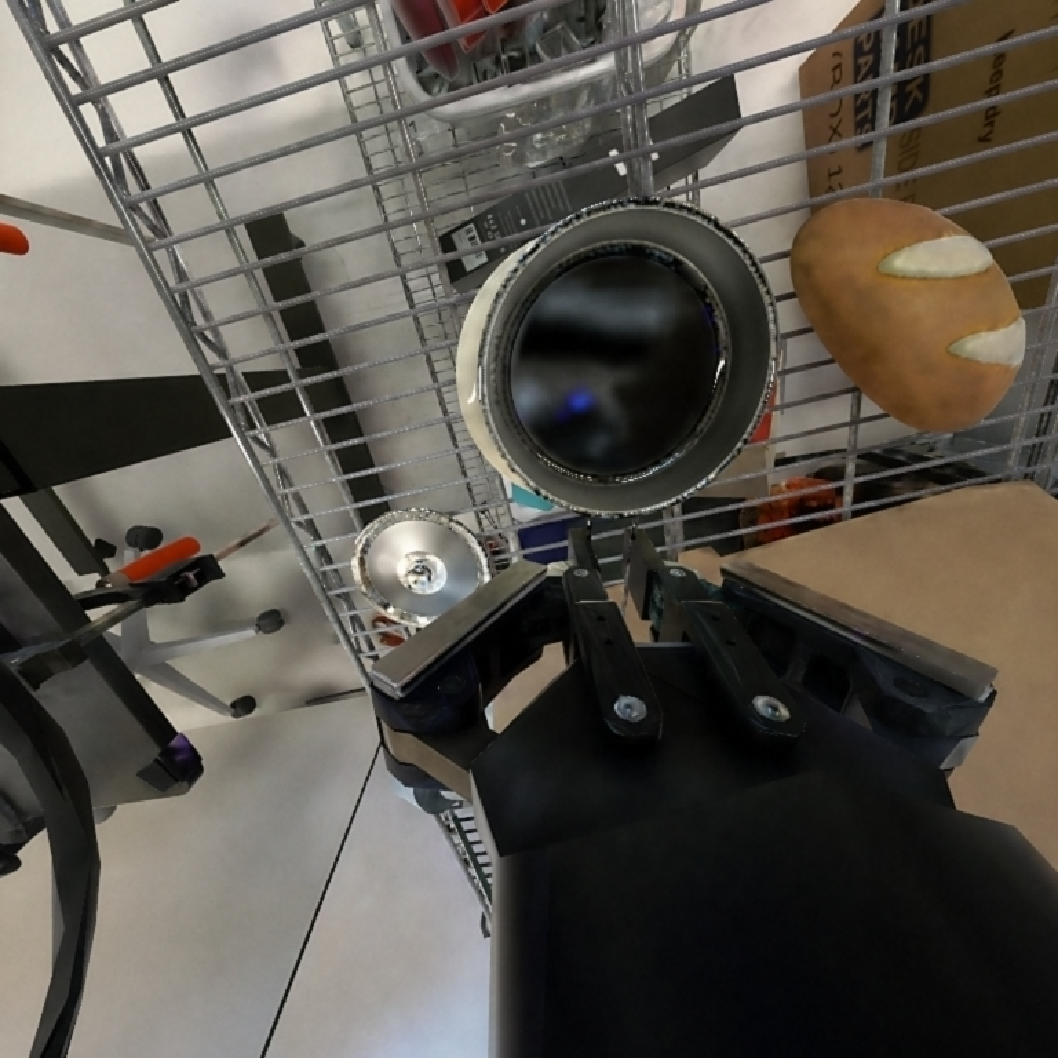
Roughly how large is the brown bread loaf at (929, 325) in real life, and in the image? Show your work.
Physical size ≈ 12.7 cm
Edges: (816, 212), (1002, 398)
Size in the image = sqrt((1002 - 816)^2 + (398 - 212)^2) = 263 px
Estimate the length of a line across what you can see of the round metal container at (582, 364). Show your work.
Physical size ≈ 9.8 cm
Edges: (497, 292), (732, 461)
Size in the image = sqrt((732 - 497)^2 + (461 - 292)^2) = 289 px
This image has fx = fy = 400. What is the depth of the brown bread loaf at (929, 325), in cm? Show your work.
Depth = focal length * physical size / size in the image = 400 * 12.7 / 263 = 19.3 cm
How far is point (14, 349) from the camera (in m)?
0.869
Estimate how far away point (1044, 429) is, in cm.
27.4
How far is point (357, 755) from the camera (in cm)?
106.2
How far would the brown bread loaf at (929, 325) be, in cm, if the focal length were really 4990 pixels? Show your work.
Depth = focal length * physical size / size in the image = 4990 * 12.7 / 263 = 241.0 cm
